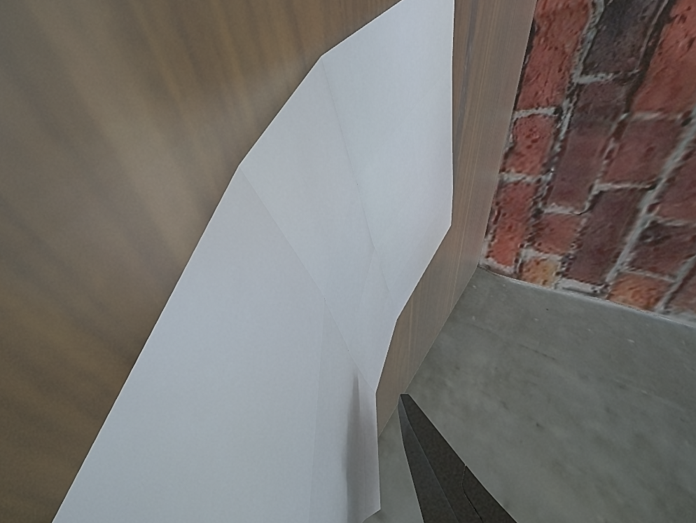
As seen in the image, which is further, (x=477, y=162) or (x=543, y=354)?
(x=543, y=354)

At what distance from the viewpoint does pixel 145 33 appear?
6.1cm

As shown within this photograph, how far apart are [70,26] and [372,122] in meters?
0.109

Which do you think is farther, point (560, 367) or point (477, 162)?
point (560, 367)

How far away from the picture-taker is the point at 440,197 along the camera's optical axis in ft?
0.815

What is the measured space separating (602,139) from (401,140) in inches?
16.63

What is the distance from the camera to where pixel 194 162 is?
7.8 cm

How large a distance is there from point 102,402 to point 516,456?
0.403 m

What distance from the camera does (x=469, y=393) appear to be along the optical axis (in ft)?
1.210

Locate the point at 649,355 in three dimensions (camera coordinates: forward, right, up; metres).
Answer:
(0.392, 0.452, -0.140)

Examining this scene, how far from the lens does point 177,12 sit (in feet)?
0.213

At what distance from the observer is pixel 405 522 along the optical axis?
270mm

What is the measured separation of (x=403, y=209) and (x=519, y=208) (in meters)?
0.416

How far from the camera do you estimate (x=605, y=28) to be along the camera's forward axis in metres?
0.328

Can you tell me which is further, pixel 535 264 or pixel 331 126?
pixel 535 264

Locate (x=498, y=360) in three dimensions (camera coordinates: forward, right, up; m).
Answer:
(0.406, 0.235, -0.153)

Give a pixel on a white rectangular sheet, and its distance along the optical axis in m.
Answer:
[287,451], 0.053 m

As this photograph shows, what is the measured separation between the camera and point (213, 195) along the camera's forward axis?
0.279ft
